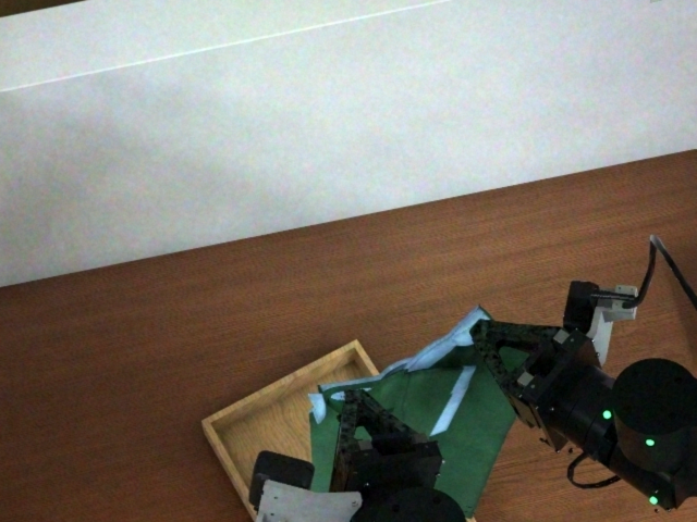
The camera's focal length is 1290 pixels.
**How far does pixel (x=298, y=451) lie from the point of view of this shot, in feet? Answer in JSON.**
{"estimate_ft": 5.0}

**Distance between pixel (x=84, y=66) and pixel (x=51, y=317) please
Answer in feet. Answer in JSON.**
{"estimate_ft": 1.3}

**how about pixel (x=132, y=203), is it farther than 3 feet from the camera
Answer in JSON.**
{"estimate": true}

